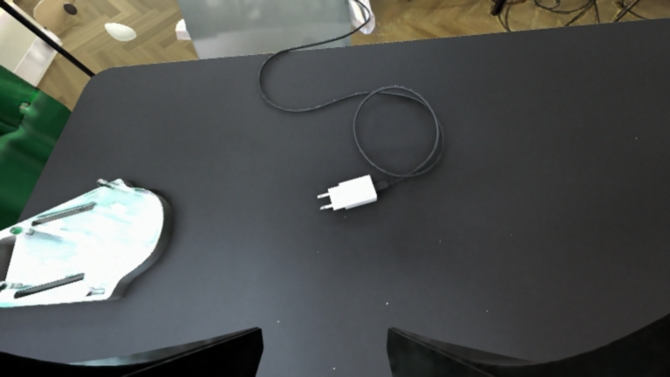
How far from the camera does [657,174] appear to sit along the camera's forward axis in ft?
1.14

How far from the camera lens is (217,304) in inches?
13.23

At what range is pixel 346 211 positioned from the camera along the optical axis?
1.212ft

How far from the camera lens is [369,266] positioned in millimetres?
336

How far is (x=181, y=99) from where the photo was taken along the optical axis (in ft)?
1.61

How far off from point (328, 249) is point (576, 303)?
1.028 ft

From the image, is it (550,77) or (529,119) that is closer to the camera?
(529,119)

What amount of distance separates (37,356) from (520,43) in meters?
0.92

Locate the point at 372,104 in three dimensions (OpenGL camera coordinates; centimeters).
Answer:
(6.7, 15.2, -44.2)

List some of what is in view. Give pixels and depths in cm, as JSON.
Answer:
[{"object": "black charging cable", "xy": [378, 187], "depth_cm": 36.8}, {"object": "white charger", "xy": [350, 199], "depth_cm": 35.2}]

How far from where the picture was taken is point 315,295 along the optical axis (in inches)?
12.94

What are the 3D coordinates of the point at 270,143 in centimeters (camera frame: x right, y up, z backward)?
(-11.3, 7.9, -42.9)

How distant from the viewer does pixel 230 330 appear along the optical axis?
322 mm

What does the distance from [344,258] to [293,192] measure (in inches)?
5.12

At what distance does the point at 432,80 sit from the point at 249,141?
35.1 centimetres

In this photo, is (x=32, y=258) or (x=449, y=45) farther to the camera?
(x=449, y=45)

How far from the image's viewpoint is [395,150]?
40.1 centimetres

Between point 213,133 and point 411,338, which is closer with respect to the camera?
point 411,338
